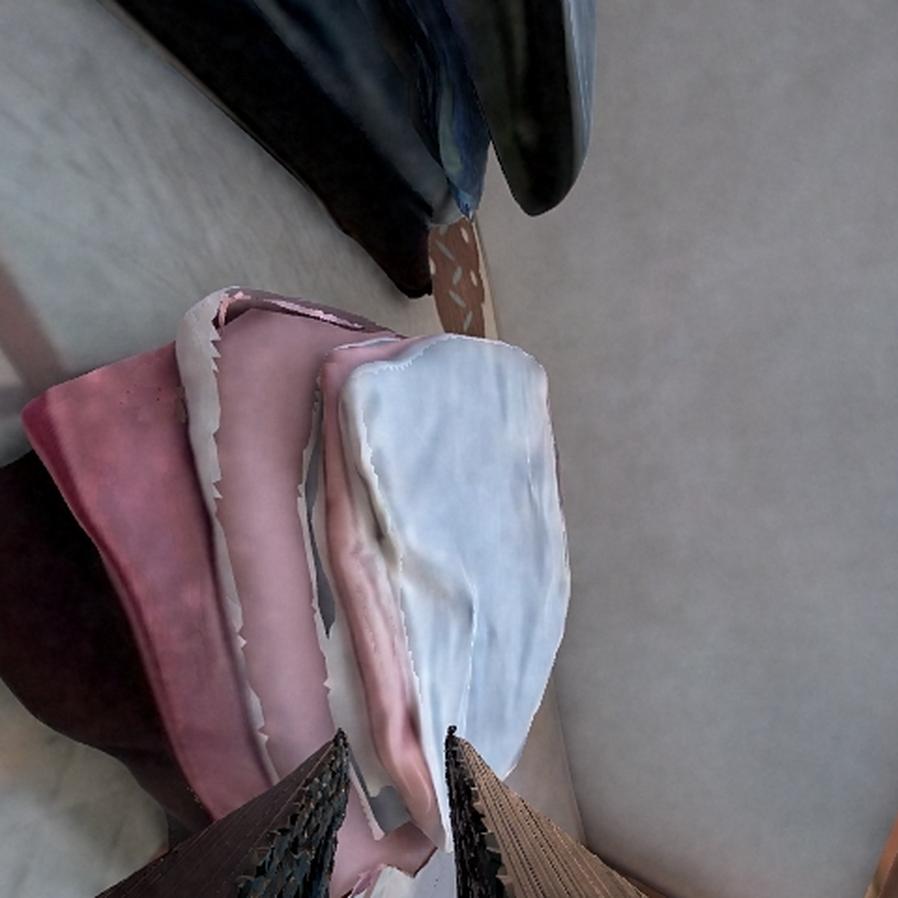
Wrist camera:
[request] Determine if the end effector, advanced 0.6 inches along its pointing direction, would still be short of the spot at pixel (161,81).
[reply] yes
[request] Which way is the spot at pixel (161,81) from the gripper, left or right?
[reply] left
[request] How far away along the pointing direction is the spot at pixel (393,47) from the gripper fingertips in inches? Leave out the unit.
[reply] 0.9
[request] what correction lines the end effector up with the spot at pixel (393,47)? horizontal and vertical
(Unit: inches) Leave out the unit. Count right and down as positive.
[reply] [-0.2, -9.9]
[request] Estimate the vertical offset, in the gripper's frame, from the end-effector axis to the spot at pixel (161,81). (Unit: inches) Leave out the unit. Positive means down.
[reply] -9.5
